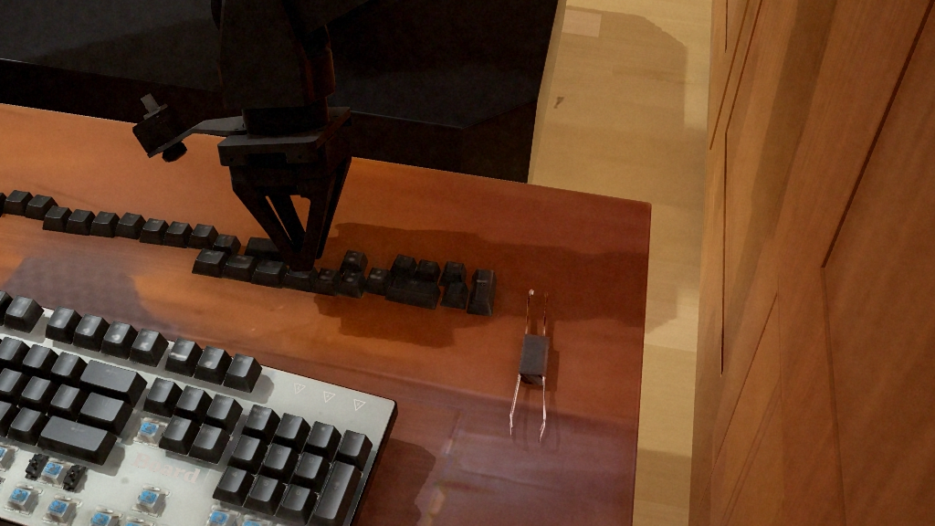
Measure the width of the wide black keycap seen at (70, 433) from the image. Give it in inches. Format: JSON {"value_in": 0.8}
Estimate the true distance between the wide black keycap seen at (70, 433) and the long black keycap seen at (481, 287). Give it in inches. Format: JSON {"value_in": 11.3}
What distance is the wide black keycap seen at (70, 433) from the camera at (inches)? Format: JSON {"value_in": 22.5}
